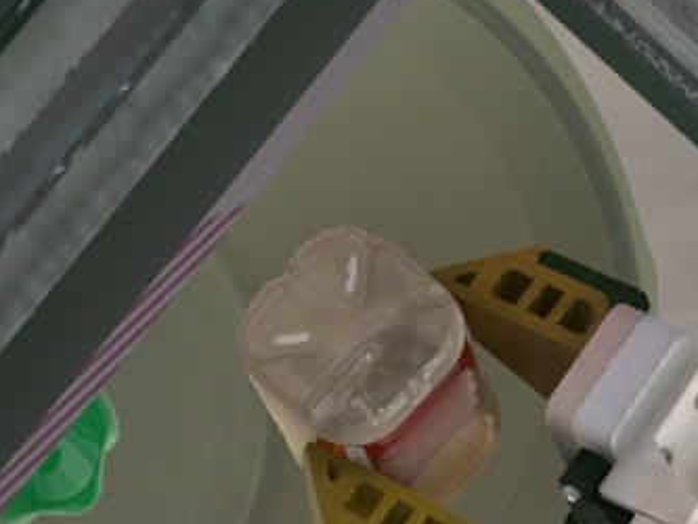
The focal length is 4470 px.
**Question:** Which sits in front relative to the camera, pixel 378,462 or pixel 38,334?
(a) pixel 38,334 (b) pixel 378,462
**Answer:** a

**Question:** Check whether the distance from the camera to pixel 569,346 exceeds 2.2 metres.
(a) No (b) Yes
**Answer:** a

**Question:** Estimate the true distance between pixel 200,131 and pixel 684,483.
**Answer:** 0.5 metres

